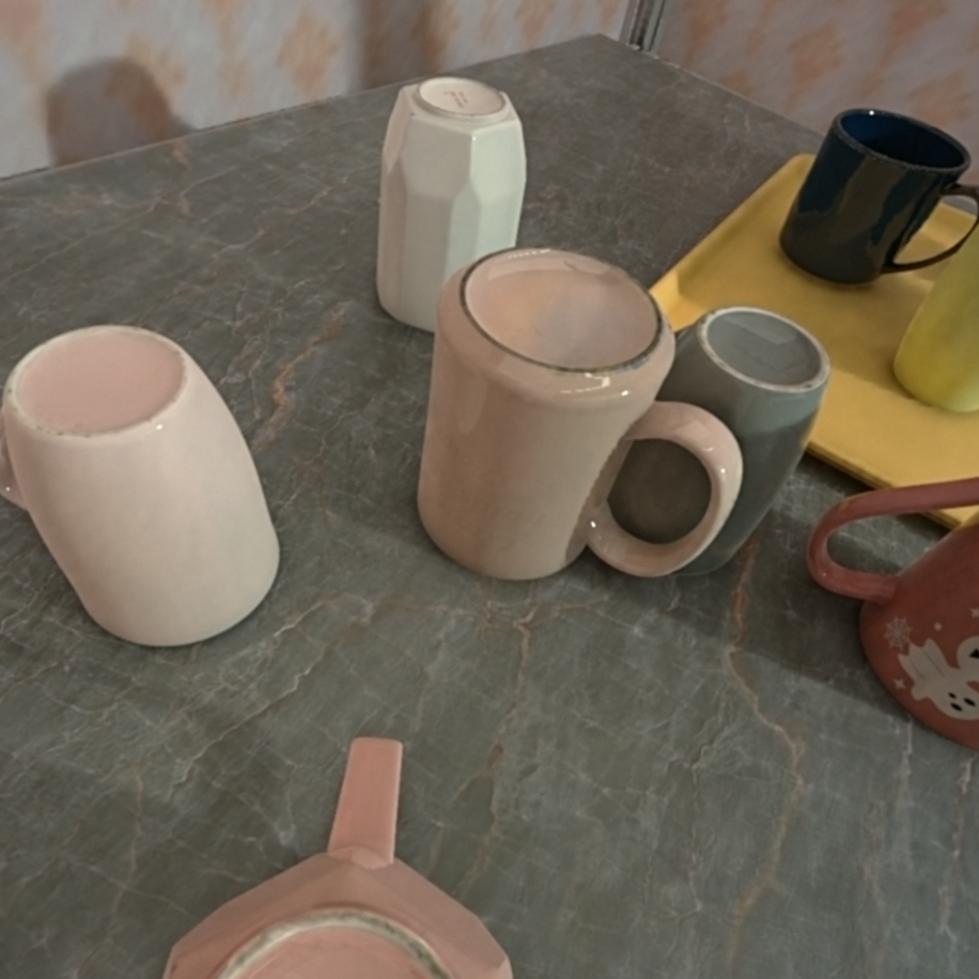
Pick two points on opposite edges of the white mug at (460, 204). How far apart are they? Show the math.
Real span ≈ 7.8 cm
Edge pixels: (380, 201), (521, 207)
Span in pixels = sqrt((521 - 380)^2 + (207 - 201)^2) = 141 px
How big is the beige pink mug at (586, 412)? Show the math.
Real span ≈ 12.6 cm
Edge pixels: (571, 561), (602, 258)
Span in pixels = sqrt((602 - 571)^2 + (561 - 258)^2) = 305 px
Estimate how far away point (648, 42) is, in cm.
78.1
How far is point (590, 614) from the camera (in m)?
0.285
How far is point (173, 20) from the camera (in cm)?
44.6
